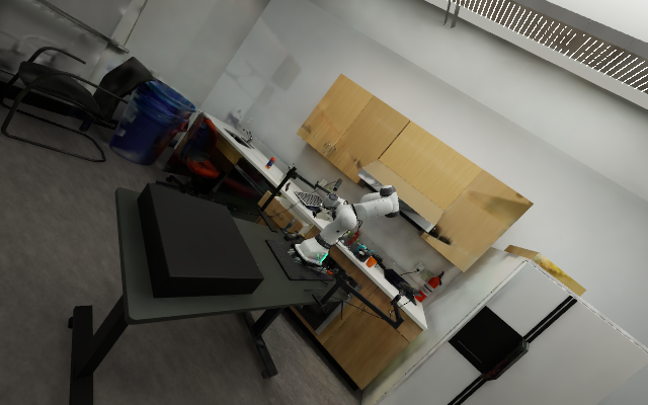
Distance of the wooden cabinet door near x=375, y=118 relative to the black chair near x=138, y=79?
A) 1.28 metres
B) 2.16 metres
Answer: B)
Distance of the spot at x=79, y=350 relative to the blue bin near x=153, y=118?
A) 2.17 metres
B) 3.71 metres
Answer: A)
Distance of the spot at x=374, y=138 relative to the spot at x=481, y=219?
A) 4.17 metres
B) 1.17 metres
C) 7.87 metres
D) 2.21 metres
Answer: B)
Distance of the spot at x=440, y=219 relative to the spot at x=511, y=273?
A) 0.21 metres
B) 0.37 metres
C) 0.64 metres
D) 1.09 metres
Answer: C)
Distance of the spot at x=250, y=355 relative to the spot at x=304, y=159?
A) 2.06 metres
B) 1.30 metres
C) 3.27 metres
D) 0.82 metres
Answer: A)
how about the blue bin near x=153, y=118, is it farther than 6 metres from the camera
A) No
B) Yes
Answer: A)
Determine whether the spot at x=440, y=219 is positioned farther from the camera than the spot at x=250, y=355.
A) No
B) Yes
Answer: B)
